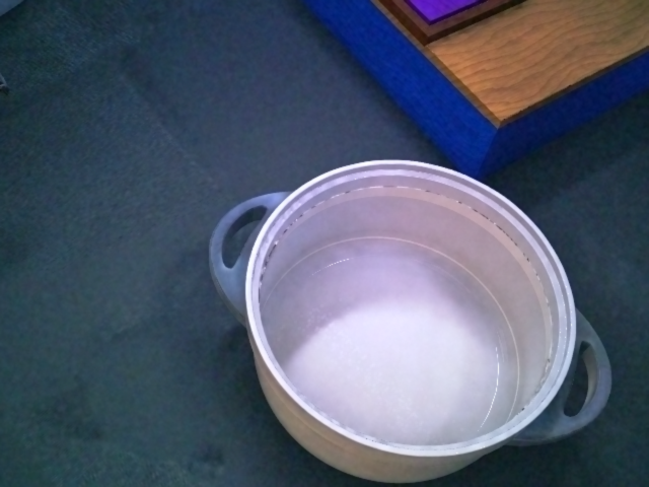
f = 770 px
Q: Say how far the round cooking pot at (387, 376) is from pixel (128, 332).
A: approx 10.6 cm
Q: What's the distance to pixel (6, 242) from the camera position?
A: About 32.4 cm.
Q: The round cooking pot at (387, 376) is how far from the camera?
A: About 30.6 cm.
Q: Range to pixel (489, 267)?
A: Close to 31.6 cm.
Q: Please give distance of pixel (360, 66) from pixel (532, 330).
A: That's roughly 17.7 cm.
